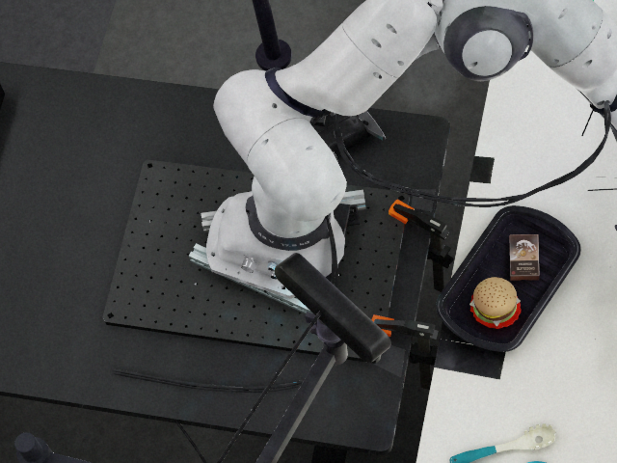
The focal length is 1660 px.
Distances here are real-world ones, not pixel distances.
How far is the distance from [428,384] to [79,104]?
77.6 centimetres

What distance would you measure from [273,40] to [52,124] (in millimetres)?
411

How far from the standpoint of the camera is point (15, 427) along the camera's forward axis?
138.87 inches

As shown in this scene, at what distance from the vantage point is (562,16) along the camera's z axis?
2.30m

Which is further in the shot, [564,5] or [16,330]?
[16,330]

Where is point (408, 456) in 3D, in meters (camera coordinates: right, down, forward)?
(0.204, 0.461, 3.402)

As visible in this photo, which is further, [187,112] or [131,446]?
[131,446]

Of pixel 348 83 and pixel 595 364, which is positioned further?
pixel 595 364

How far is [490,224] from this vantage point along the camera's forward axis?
271.7 cm

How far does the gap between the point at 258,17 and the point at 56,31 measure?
1.30 meters

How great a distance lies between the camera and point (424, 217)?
2696 mm

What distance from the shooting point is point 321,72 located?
2310 millimetres

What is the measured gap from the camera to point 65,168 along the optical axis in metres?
2.85

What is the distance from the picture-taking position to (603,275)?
2686 millimetres

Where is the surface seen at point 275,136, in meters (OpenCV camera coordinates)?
(-0.047, -0.134, 2.343)

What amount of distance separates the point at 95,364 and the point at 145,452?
2.710 ft

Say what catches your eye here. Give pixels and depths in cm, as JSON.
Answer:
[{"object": "small brown food box", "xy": [519, 262], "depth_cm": 269.0}, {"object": "pasta server", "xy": [521, 444], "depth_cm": 256.7}, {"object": "toy hamburger", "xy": [502, 303], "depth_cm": 261.1}]

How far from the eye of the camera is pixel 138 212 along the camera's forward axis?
2.78m
